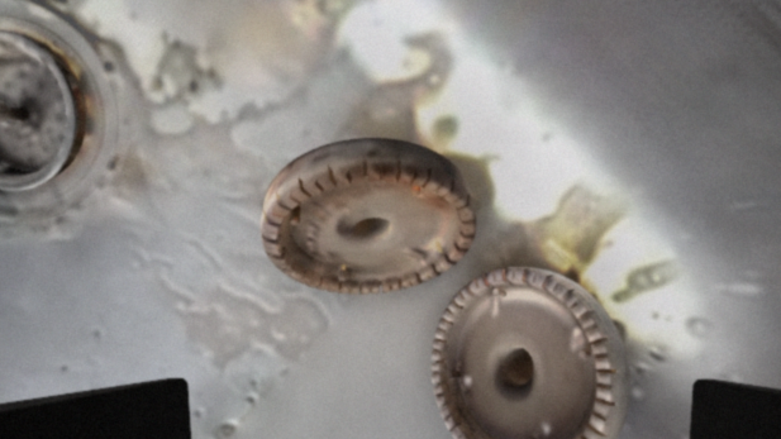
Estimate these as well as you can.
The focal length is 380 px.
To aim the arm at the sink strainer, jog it 7.0 inches left and 3.2 inches up.
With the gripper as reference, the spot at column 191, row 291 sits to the left.
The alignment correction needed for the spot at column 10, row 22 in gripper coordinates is 6.8 inches left and 4.2 inches up.
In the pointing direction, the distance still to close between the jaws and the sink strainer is 3.9 inches.
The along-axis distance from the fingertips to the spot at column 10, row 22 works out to 3.8 inches.
